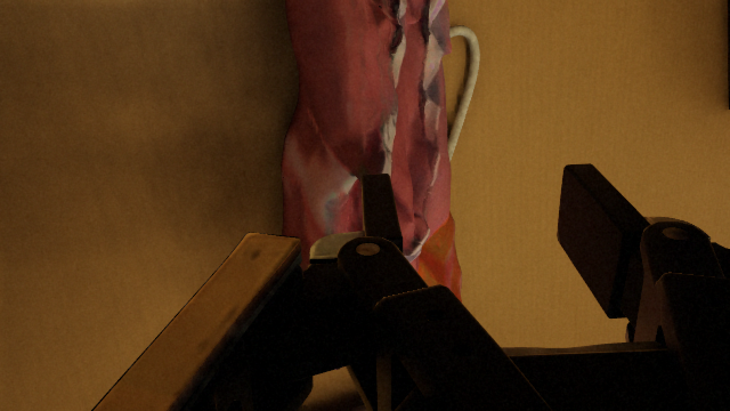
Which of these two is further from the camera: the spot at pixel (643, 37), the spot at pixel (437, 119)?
The spot at pixel (643, 37).
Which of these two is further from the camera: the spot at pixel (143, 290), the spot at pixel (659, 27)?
The spot at pixel (659, 27).
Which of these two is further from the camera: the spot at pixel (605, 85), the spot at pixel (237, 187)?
The spot at pixel (605, 85).
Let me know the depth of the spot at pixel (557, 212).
440 mm.
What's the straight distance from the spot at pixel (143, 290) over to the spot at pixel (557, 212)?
273 mm.
